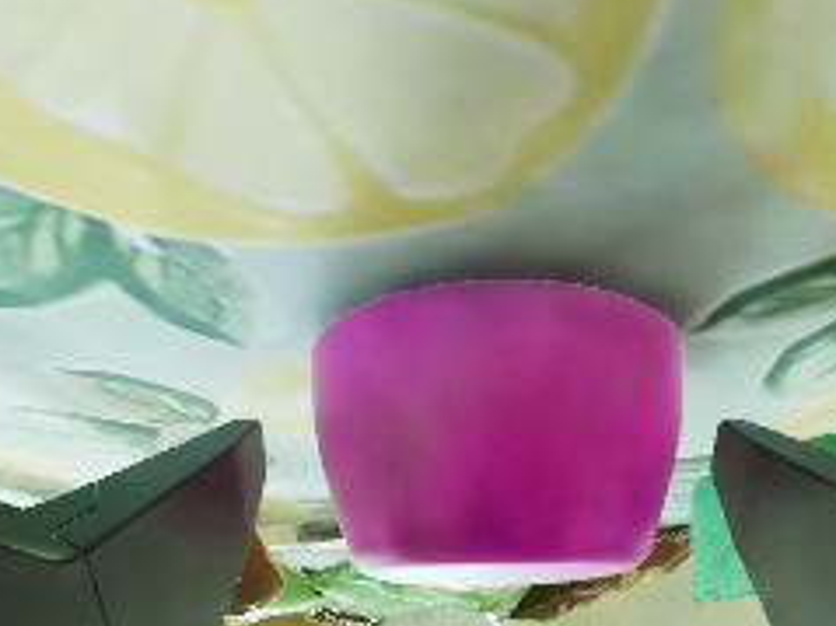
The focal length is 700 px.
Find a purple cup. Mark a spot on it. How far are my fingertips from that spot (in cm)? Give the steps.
Where the fingertips would meet: at (493, 456), depth ≈ 10.9 cm
Purple cup: at (526, 466), depth ≈ 7.8 cm
Forward = object depth - fingertip depth = 7.8 - 10.9 = -3.1 cm
Right of the fingertips ≈ 0.3 cm
Down from the fingertips ≈ -0.7 cm
Distance = √(forward² + right² + down²) = √((-3.1)² + 0.3² + (-0.7)²) = 3.2 cm
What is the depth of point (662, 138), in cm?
6.6
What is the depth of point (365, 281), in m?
0.090
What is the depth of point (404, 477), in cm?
8.1
